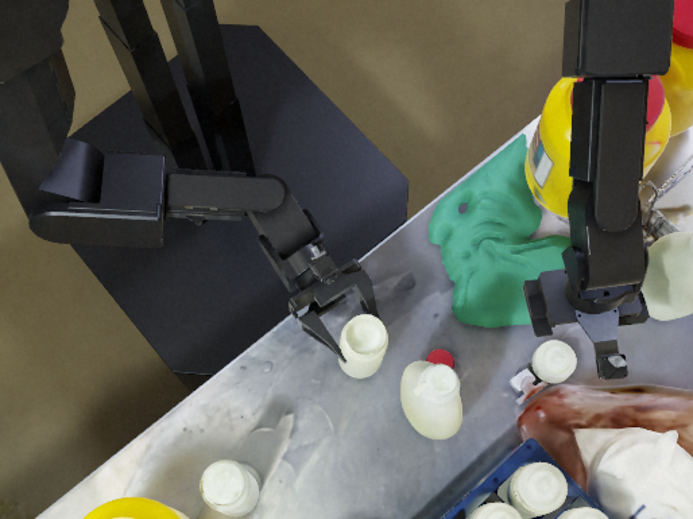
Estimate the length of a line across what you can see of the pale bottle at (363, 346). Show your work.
Real size ≈ 5.6 cm
Edges: (339, 338), (384, 353)
Apparent size = √((384 - 339)² + (353 - 338)²) = 47 px
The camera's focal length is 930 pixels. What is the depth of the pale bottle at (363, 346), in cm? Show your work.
Depth = focal length × real size / apparent size = 930 × 5.6 / 47 = 110.8 cm
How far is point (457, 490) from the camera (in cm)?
120.0
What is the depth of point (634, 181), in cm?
92.5
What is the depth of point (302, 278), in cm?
118.4
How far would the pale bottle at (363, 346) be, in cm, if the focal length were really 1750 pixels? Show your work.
Depth = focal length × real size / apparent size = 1750 × 5.6 / 47 = 208.5 cm
